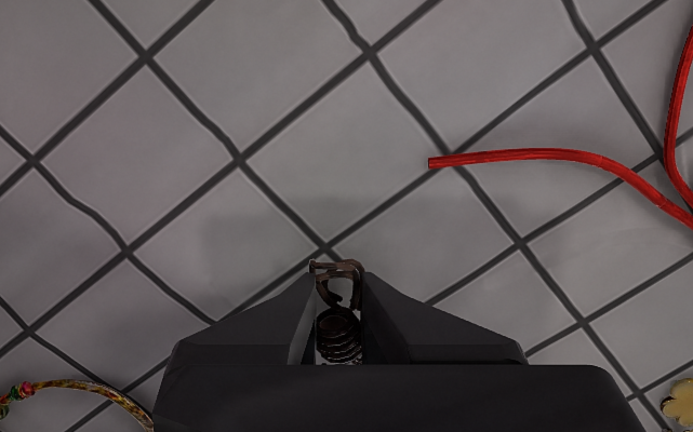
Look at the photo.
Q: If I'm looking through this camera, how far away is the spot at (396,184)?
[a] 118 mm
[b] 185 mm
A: [b] 185 mm
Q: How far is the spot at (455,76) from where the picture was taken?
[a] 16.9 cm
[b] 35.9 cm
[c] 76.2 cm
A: [a] 16.9 cm
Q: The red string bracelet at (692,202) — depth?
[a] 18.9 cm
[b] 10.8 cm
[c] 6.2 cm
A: [a] 18.9 cm
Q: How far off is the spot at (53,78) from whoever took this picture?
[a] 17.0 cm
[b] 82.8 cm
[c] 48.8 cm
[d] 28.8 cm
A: [a] 17.0 cm
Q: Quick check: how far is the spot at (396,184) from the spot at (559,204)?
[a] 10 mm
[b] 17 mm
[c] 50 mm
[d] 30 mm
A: [c] 50 mm
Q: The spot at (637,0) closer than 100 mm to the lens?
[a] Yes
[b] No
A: [b] No
